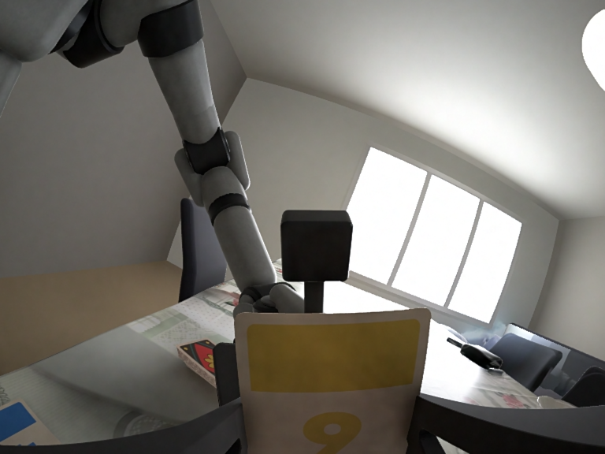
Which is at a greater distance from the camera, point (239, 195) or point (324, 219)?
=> point (239, 195)
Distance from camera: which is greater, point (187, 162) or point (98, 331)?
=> point (98, 331)
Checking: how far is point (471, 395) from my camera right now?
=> approximately 410 mm
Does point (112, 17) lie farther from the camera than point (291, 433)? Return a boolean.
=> true
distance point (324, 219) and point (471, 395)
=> approximately 562 mm
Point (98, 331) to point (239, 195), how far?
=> approximately 1498 mm
